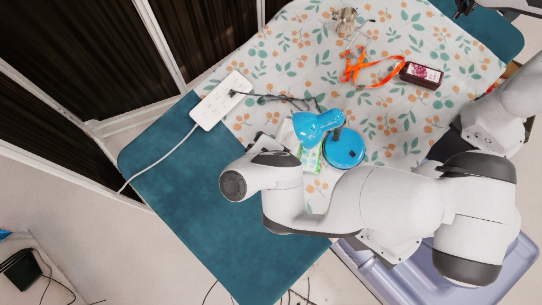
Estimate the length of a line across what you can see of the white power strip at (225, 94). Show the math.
Actual size: about 24.3 cm
Endpoints: (194, 125), (244, 77)
Apparent size = sqrt((244 - 194)^2 + (125 - 77)^2) = 69 px
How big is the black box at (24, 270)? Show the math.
Actual size: about 13.3 cm
Endpoints: (17, 261), (34, 282)
Apparent size = sqrt((34 - 17)^2 + (282 - 261)^2) = 27 px
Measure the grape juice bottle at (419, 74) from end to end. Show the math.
Actual size: about 14.1 cm
Endpoints: (401, 69), (441, 82)
Apparent size = sqrt((441 - 401)^2 + (82 - 69)^2) = 42 px
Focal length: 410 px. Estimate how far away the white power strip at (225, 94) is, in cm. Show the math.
Distance = focal length * actual size / apparent size = 410 * 24.3 / 69 = 144.4 cm
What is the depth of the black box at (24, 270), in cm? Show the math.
Distance = focal length * actual size / apparent size = 410 * 13.3 / 27 = 202.0 cm
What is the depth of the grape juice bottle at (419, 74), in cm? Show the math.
Distance = focal length * actual size / apparent size = 410 * 14.1 / 42 = 137.6 cm
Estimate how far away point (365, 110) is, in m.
1.424
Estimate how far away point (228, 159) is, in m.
1.382
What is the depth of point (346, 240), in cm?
161.4
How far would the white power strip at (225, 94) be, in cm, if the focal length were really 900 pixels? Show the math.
Distance = focal length * actual size / apparent size = 900 * 24.3 / 69 = 317.0 cm
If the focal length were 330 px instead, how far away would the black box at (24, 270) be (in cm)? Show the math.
Distance = focal length * actual size / apparent size = 330 * 13.3 / 27 = 162.6 cm
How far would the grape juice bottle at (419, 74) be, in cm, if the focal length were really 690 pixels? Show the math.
Distance = focal length * actual size / apparent size = 690 * 14.1 / 42 = 231.6 cm
